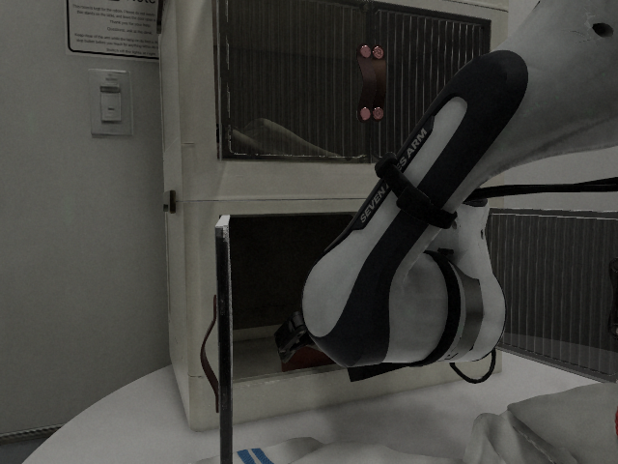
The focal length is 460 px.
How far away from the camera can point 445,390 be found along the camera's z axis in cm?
64.1

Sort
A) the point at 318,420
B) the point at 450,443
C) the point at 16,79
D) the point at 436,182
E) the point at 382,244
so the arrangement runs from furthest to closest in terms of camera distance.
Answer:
the point at 16,79 > the point at 318,420 > the point at 450,443 > the point at 382,244 > the point at 436,182

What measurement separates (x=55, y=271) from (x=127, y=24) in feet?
1.514

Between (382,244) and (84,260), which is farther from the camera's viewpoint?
(84,260)

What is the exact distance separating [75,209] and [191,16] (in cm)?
47.7

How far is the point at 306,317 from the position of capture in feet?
1.222

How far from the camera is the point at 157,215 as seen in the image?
2.834ft

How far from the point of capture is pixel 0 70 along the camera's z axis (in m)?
0.780

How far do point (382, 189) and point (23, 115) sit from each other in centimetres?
73.6

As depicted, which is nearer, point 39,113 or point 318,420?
point 318,420

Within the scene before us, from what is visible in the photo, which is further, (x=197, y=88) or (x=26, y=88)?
(x=26, y=88)

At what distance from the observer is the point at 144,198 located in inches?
33.67

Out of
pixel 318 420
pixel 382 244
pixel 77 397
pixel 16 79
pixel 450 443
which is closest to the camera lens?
pixel 382 244

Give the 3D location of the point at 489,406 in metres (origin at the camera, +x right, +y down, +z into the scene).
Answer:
(0.231, 0.223, 0.589)

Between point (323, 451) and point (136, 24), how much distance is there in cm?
78.4

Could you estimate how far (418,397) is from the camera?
618 mm

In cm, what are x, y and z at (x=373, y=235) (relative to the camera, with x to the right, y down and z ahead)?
(4.6, 0.2, 32.9)

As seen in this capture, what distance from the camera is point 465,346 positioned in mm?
379

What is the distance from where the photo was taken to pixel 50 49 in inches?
31.43

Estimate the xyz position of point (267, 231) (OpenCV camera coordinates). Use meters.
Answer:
(-0.076, -0.001, 0.847)

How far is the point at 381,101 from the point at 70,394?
75.0cm

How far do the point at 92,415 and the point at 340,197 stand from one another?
1.370 feet

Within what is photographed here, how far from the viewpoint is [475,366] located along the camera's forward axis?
2.232ft
